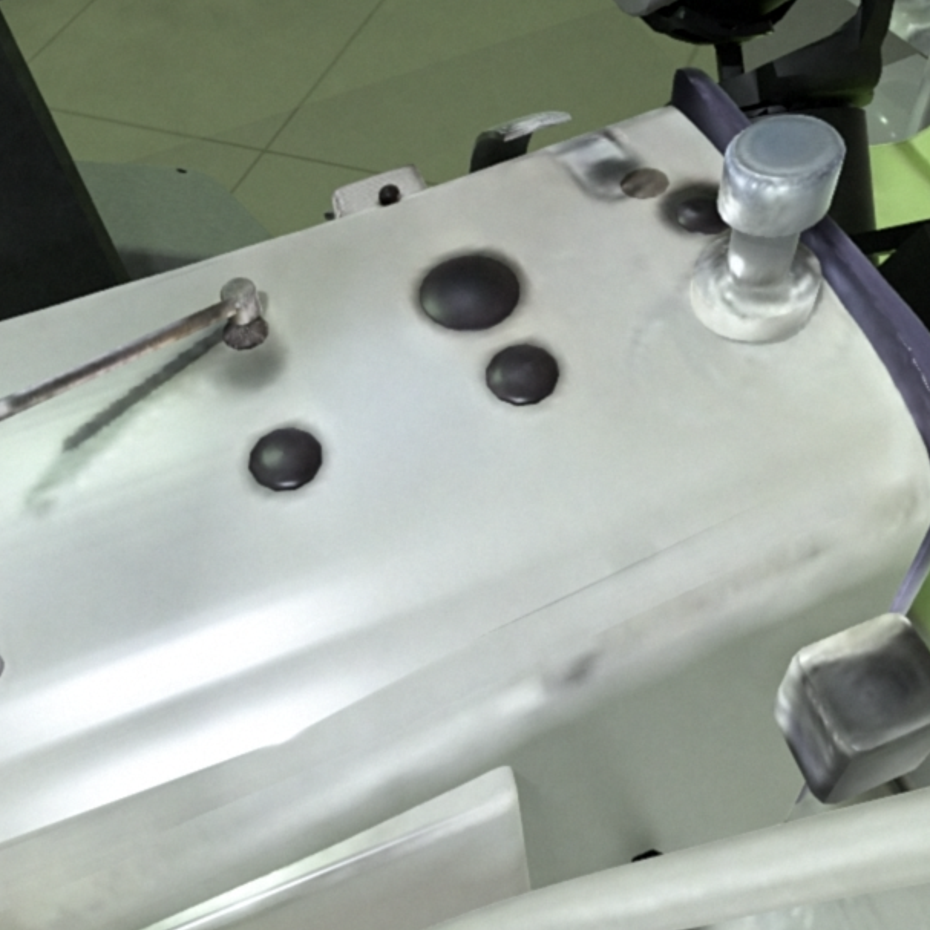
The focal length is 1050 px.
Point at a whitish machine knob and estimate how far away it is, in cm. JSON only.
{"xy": [772, 204], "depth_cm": 12.7}
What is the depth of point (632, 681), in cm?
14.3
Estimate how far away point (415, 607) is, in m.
0.132
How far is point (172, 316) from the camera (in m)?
0.161
